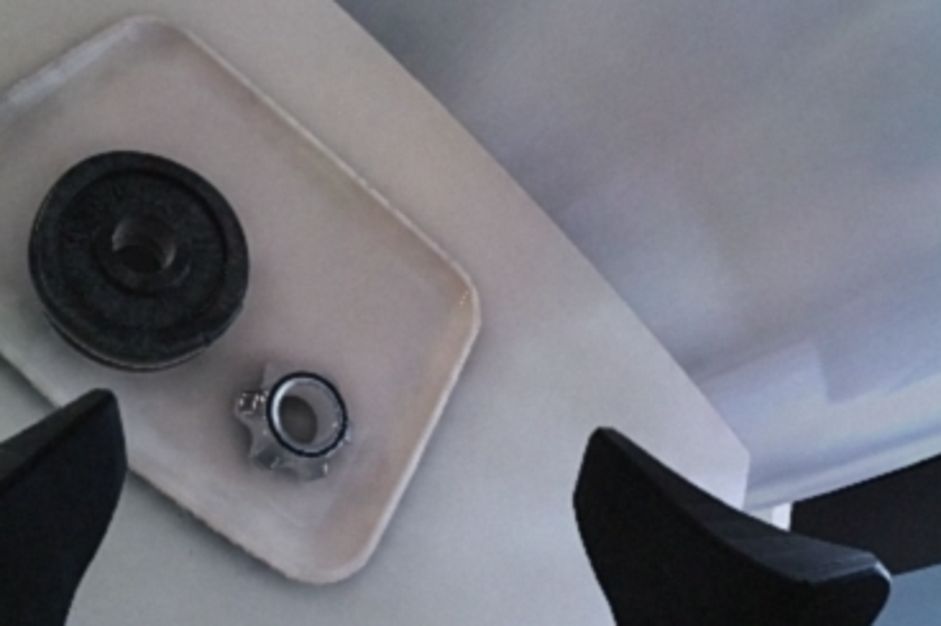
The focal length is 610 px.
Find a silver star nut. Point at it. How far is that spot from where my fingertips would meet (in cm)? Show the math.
Where the fingertips would meet: at (355, 455), depth ~ 12.2 cm
Silver star nut: at (295, 381), depth ~ 25.2 cm
Ahead = object depth - fingertip depth = 25.2 - 12.2 = 13.0 cm
Right of the fingertips ~ -3.5 cm
Down from the fingertips ~ 1.0 cm
Total distance = sqrt(ahead**2 + right**2 + down**2) = sqrt(13.0**2 + (-3.5)**2 + 1.0**2) = 13.5 cm
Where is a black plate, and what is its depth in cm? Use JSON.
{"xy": [167, 190], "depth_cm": 24.5}
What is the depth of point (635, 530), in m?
0.10
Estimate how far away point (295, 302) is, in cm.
28.9
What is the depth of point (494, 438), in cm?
32.5
